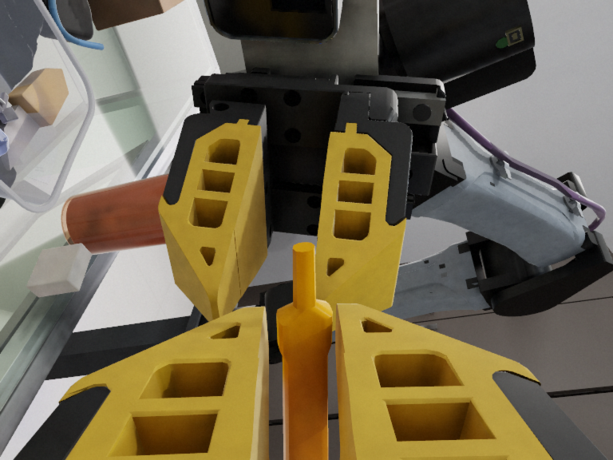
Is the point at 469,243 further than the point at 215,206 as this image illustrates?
Yes

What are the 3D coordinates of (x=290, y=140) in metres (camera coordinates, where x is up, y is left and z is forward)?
(0.034, 0.006, 0.194)

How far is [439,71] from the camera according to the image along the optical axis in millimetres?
243

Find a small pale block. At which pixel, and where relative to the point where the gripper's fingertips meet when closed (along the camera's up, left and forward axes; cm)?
(51, 279), offset (-1.7, 18.1, 26.0)

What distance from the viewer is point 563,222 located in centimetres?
40.0

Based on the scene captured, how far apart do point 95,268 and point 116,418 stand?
1.370 feet

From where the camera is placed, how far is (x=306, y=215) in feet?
0.701

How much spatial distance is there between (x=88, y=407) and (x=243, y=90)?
14.4 cm

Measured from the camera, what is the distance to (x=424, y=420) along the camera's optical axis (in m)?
0.065

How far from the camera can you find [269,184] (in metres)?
0.201

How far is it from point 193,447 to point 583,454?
0.152ft

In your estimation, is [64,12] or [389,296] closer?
[389,296]

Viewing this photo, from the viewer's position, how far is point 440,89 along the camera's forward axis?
0.183 m

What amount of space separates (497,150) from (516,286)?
16.8 cm

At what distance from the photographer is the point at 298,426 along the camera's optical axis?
3.87 inches

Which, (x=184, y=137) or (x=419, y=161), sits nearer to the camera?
(x=184, y=137)

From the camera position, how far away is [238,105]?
0.584 ft

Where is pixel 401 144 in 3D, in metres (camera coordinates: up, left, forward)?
(0.027, -0.031, 0.160)
